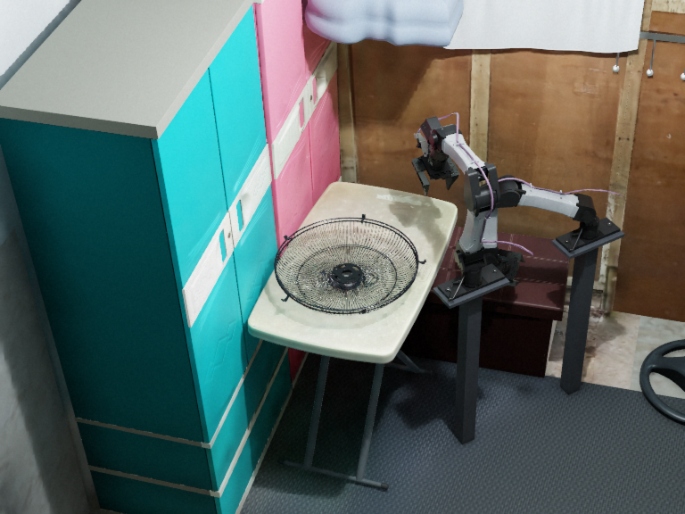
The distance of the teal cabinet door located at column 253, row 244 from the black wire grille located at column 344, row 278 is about 0.31 metres.
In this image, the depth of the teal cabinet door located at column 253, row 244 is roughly 3.79 metres.
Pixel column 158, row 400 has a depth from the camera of 3.61 metres.
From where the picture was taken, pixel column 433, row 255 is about 3.97 metres away.
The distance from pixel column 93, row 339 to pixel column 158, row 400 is 0.27 metres.
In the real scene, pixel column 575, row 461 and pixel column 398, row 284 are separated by 0.96 metres, point to point.
